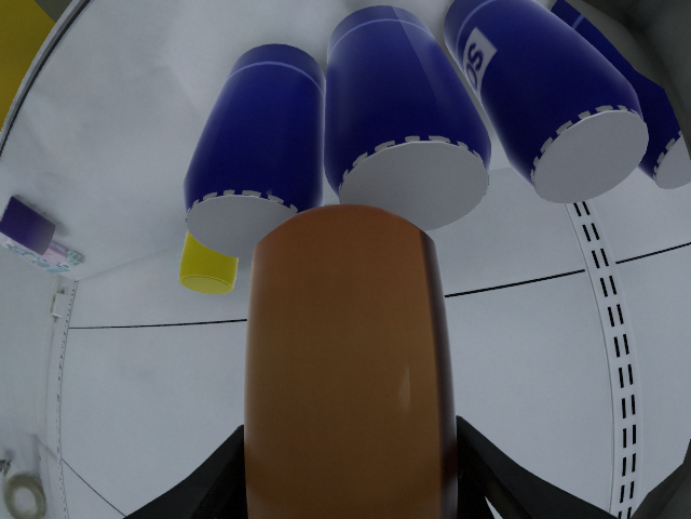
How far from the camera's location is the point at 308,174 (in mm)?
113

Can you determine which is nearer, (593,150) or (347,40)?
(593,150)

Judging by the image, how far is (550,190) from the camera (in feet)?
0.313

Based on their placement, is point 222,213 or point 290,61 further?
point 290,61

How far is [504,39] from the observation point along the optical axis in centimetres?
8.3

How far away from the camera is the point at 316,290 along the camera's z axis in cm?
6.9

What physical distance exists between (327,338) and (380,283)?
0.018 metres

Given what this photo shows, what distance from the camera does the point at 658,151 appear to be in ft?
0.227

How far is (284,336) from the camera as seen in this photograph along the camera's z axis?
0.067 metres

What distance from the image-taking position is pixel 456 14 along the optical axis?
0.364ft

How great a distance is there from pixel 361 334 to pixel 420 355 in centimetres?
1.6

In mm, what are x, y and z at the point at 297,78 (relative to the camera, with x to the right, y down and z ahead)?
(-24, -91, 130)

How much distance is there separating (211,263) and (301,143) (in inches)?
6.44

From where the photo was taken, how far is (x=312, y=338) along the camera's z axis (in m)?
0.064

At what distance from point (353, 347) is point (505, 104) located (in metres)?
0.098

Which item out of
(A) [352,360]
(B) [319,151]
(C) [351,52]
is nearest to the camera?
(A) [352,360]

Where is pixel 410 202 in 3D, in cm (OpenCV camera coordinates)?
(2.4, -2.1, 10.5)

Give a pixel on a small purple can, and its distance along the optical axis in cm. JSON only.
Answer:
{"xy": [16, 212], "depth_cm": 21.2}

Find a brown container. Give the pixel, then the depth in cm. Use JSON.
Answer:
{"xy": [382, 434], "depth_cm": 5.5}
